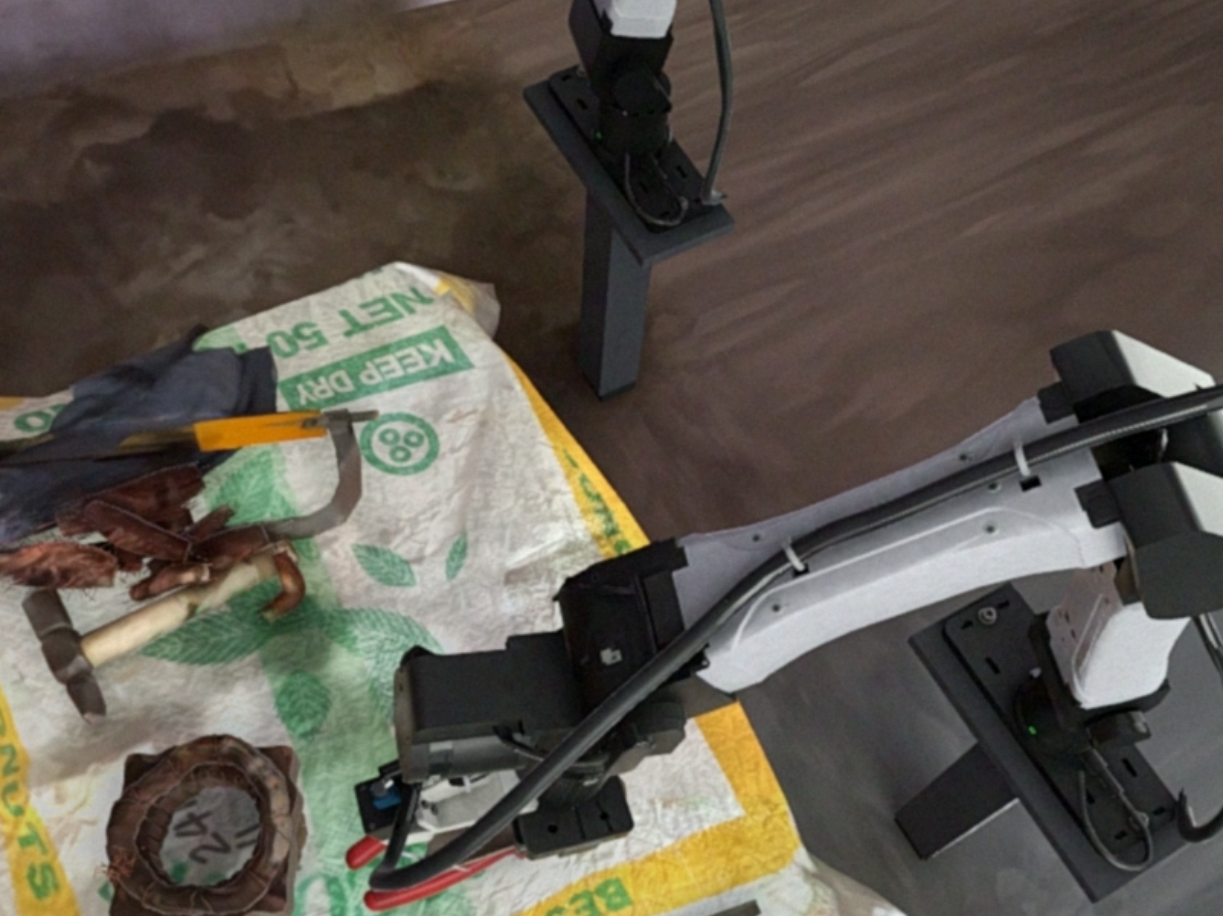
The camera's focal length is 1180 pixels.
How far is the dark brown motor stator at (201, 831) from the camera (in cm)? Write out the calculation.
Real size ≈ 12.4 cm
Endpoints: (105, 826), (306, 837)
Size in pixels = sqrt((306 - 105)^2 + (837 - 826)^2) = 201 px
Distance = focal length * real size / size in pixels = 1180 * 12.4 / 201 = 72.8 cm
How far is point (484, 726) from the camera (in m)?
0.548
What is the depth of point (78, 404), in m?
0.928
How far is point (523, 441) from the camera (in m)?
0.948
